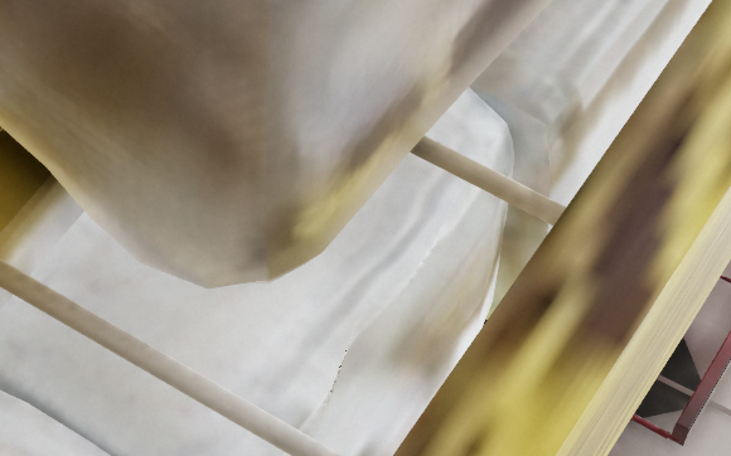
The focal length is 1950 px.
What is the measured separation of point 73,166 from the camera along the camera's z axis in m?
0.263

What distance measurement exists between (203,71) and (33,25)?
1.06 inches

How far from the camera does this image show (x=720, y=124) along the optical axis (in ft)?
0.912

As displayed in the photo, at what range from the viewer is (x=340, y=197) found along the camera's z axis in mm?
259

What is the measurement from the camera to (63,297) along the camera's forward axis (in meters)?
0.271

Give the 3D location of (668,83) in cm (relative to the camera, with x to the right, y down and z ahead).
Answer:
(4.4, -2.1, 28.1)

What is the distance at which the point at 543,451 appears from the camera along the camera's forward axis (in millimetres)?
250

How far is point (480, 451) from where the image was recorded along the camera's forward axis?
0.250 m

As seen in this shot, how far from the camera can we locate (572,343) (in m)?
0.259

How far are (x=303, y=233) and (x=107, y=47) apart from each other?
3.9 cm

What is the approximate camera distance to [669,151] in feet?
0.903

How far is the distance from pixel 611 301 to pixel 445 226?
168mm

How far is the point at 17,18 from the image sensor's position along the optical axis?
0.243 m

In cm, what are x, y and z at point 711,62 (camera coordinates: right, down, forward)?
(5.0, -2.4, 28.4)

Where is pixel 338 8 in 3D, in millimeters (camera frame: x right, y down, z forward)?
(-3, -26, 229)
